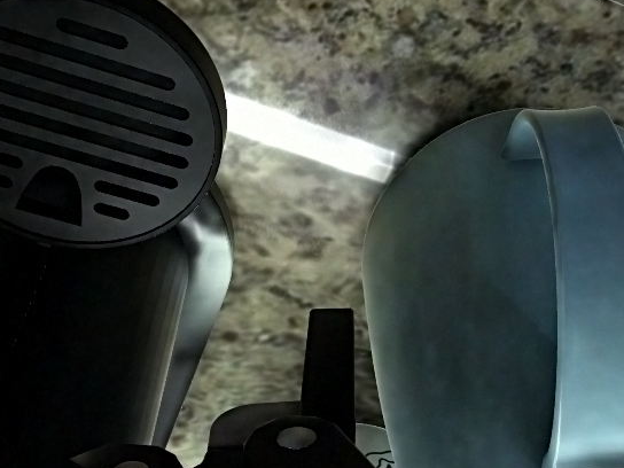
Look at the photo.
What lateral correction lines the TCP up with the surface at (403, 443) in mm?
16 millimetres to the left or so.
For the surface at (403, 443), give the up-or-down offset from the gripper's boresight in the wrist image. I need it in mm.
Move 97 millimetres down.
Estimate how much forward motion is left before the fingertips draw level with the surface at (403, 443). I need it in mm.
I'd say 126 millimetres.
